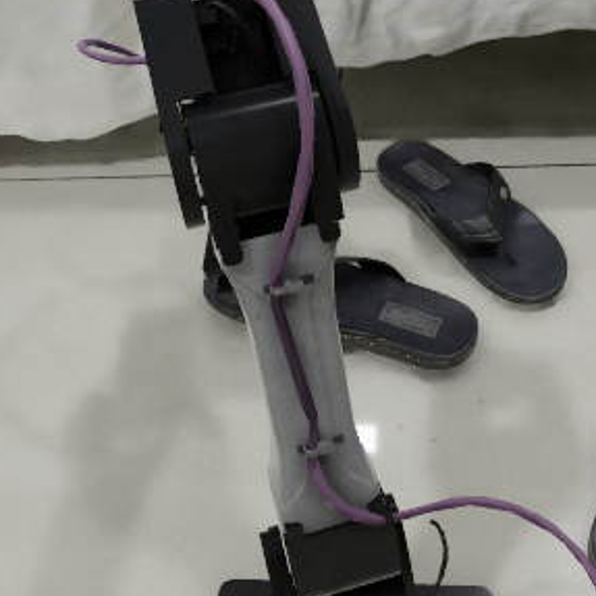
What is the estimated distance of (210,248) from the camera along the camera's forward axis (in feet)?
2.573

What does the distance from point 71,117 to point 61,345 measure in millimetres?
289

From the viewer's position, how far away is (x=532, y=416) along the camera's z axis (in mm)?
781

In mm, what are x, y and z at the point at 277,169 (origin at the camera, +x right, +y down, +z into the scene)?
(-10, -62, 407)

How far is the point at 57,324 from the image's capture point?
35.76 inches

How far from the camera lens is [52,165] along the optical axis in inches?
42.82

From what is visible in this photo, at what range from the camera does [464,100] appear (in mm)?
1098

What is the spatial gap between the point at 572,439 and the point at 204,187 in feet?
1.611

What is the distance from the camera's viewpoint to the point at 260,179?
0.409 metres

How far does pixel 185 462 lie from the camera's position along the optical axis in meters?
0.786

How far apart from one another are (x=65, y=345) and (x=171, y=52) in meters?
0.532

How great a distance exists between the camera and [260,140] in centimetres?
40.3

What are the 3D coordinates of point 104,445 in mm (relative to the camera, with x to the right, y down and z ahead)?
(-177, 134, 806)

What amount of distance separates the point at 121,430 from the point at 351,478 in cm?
36.6
